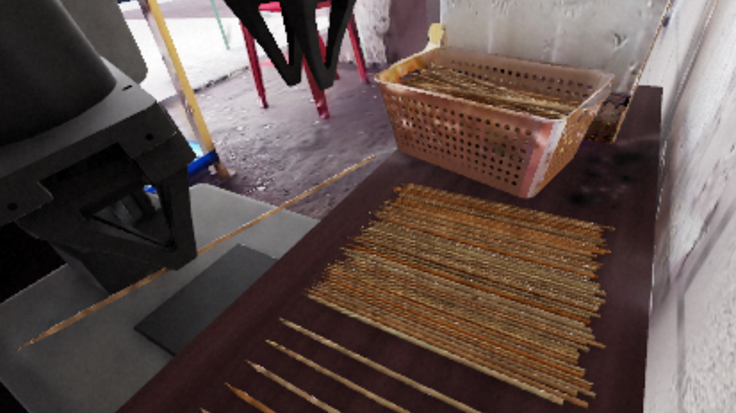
Q: For my depth test, please say which of the red plastic chair at (245, 32) and the surface at (18, 171) is the farther object.
A: the surface at (18, 171) B: the red plastic chair at (245, 32)
A: B
Q: Depth to the surface at (259, 72), please.
A: 1695 mm B: 2831 mm C: 4729 mm
A: A
Q: From the viewpoint of this shot, is the pinkish perforated basket at (546, 145) under 200 mm away?
A: No B: Yes
A: A
Q: Which is closer to the camera if you compare the surface at (400, 275) and the surface at (122, 239)?
A: the surface at (400, 275) B: the surface at (122, 239)
A: B
Q: From the camera, how far is the surface at (531, 189)?
A: 71 mm B: 225 mm C: 402 mm D: 126 mm
A: C
Q: closest to cam between the surface at (576, 307) and the surface at (20, 148)?
A: the surface at (576, 307) B: the surface at (20, 148)
A: B
